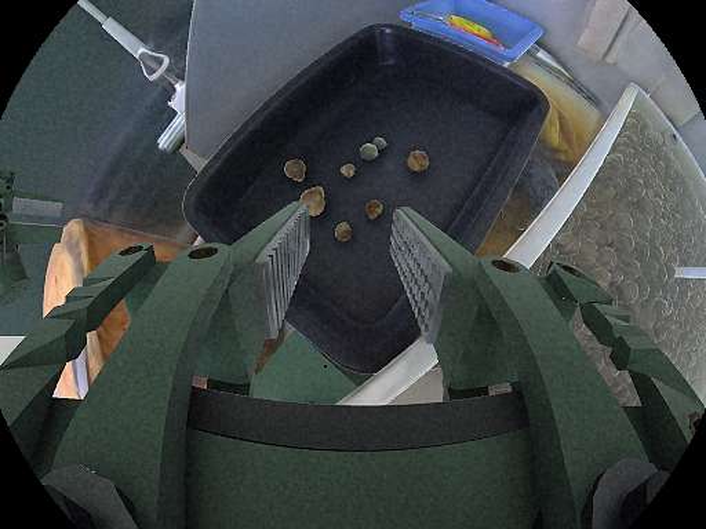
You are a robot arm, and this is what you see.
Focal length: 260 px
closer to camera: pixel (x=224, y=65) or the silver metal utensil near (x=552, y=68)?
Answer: pixel (x=224, y=65)
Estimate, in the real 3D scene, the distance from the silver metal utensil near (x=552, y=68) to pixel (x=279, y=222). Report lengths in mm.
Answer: 491
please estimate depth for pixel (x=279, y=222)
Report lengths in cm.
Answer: 8.1
